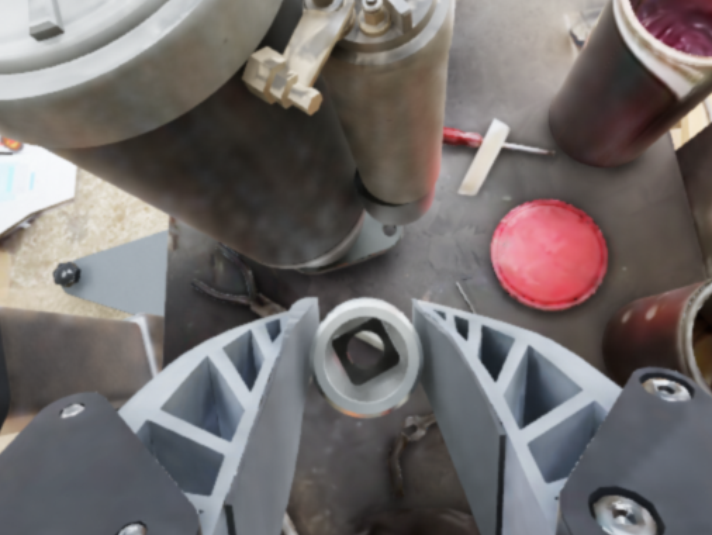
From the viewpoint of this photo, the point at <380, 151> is 23.0 centimeters away.
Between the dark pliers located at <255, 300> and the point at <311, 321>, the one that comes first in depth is the point at <311, 321>.
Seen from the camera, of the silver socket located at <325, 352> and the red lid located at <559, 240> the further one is the red lid.
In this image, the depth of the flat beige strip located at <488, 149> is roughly 49.0 centimeters.
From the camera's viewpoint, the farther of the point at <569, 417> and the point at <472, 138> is the point at <472, 138>.
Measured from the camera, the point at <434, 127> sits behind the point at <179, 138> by 6.1 centimeters.
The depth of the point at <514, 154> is 49.8 centimeters.
